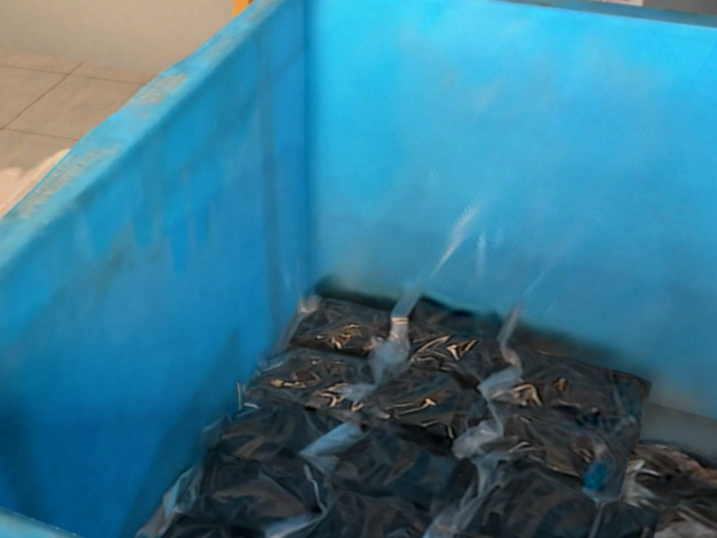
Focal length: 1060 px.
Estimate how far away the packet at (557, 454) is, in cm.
56.8
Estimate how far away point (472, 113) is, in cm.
59.8
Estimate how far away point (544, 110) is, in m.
0.577
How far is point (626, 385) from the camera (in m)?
0.632
